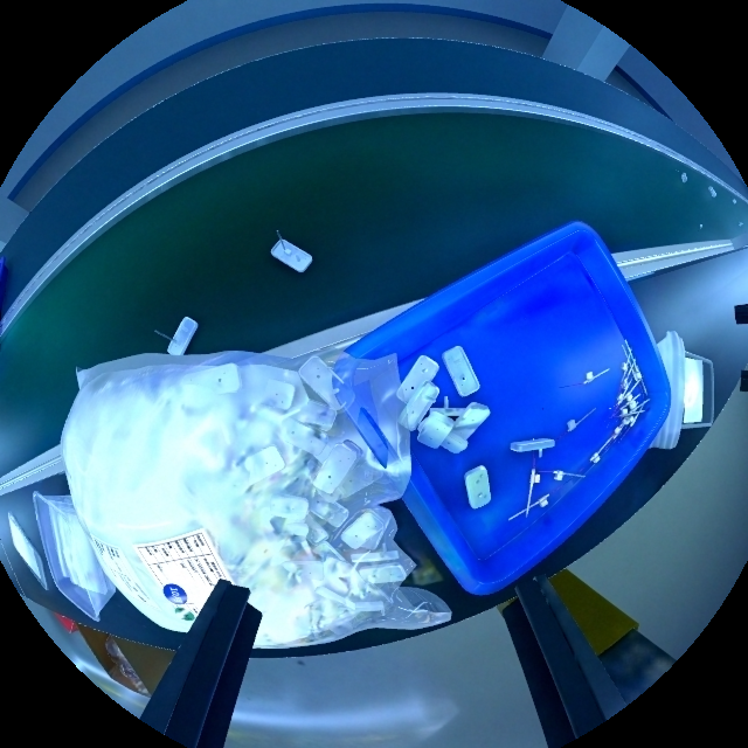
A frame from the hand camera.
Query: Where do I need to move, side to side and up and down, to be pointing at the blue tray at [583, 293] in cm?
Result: 23.4 cm right; 12.8 cm up
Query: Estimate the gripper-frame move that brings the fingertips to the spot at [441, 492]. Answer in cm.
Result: 5.5 cm right; 5.7 cm down; 13.1 cm forward
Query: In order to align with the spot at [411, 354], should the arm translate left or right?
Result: Right
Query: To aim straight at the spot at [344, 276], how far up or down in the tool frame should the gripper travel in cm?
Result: 12.9 cm up
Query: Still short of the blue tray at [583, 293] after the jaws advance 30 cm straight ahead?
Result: Nope
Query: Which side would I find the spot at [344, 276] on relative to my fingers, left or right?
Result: Left
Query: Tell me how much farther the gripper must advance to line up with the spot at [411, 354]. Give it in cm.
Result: About 16.8 cm
